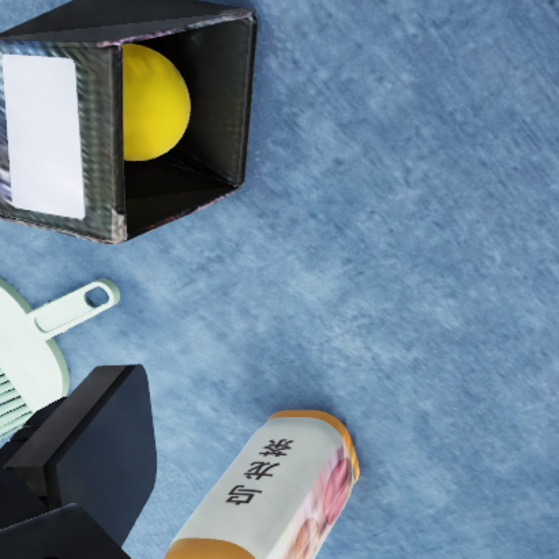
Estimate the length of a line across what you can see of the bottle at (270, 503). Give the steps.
True size ≈ 7.1 cm
Opposite edges: (226, 469), (322, 543)
Size in pixels = √((322 - 226)² + (543 - 469)²) = 121 px
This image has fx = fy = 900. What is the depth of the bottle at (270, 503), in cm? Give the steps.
Depth = focal length · true size / size in pixels = 900 · 7.1 / 121 = 52.8 cm
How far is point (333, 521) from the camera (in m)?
0.546
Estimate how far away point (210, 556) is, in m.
0.465
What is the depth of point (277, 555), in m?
0.483
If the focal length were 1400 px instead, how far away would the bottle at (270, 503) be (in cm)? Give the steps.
Depth = focal length · true size / size in pixels = 1400 · 7.1 / 121 = 82.1 cm
